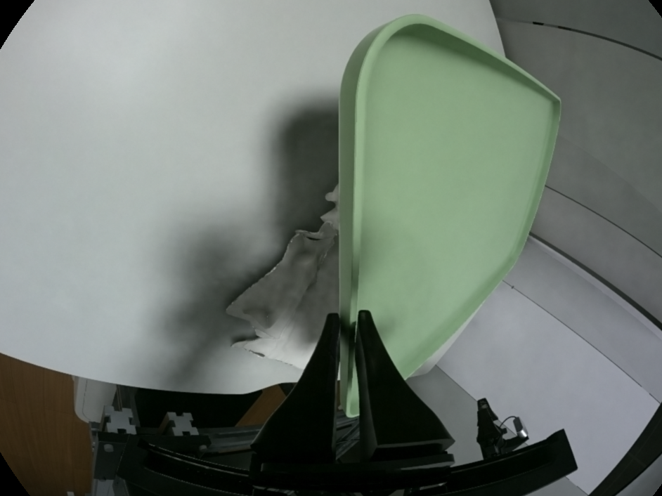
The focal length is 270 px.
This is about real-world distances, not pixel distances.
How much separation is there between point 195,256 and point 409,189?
0.153 metres

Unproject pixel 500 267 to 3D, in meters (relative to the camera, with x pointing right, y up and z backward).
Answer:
(0.250, -0.028, -0.349)

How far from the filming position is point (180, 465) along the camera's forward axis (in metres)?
0.065

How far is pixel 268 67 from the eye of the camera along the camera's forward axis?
0.479 feet

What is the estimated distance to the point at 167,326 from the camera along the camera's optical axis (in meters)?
0.195

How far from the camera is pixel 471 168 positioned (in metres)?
0.154

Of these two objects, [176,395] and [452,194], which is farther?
[176,395]

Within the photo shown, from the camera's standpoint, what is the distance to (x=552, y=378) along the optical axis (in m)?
0.623

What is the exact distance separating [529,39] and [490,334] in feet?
2.930

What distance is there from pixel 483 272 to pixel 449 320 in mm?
75

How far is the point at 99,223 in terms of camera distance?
129mm

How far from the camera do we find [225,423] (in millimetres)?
738

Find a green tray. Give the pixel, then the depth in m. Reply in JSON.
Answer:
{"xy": [471, 177], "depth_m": 0.159}

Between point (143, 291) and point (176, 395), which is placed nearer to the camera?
point (143, 291)

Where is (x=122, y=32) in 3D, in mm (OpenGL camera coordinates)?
(-115, 117, -84)

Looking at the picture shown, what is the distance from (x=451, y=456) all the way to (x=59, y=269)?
0.753 ft

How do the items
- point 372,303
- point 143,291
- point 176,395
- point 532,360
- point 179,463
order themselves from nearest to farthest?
1. point 179,463
2. point 372,303
3. point 143,291
4. point 176,395
5. point 532,360

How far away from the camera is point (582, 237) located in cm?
52.3
